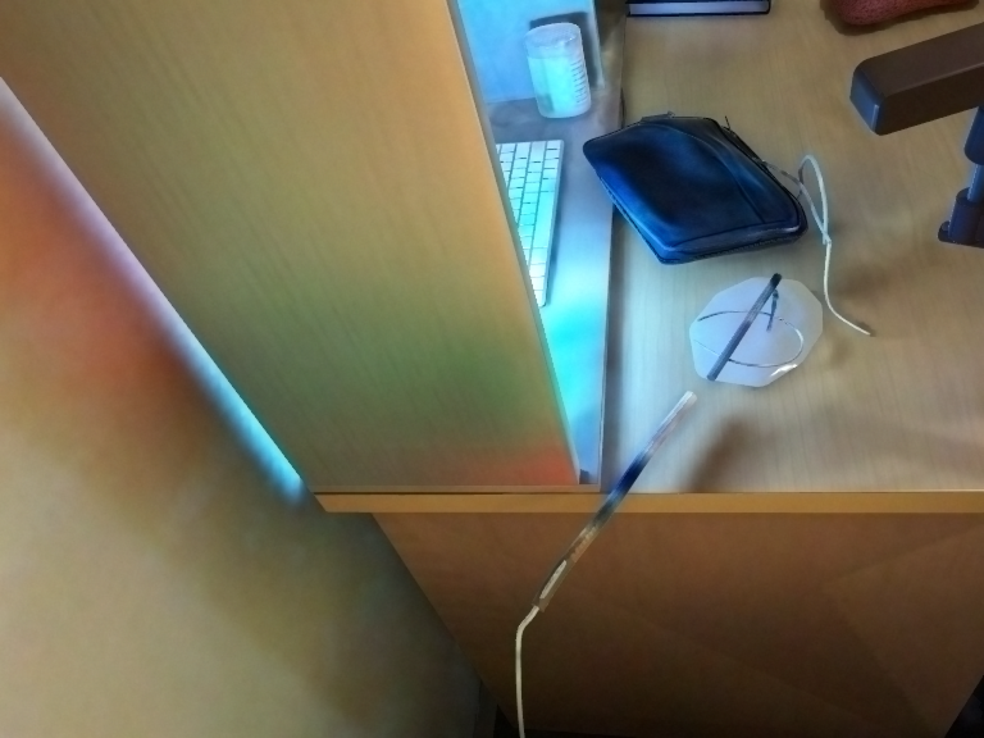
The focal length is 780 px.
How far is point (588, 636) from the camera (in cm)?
90.6
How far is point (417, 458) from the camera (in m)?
0.612
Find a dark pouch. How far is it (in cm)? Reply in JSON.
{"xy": [687, 171], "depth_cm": 76.4}
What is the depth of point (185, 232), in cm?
46.1
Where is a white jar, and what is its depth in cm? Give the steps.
Location: (555, 91)
Endpoints: (555, 57), (566, 116)
Span in the image = √((566 − 555)² + (116 − 57)²) = 60 px
True span ≈ 7.4 cm
Depth = focal length × true span / span in the image = 780 × 7.4 / 60 = 96.2 cm
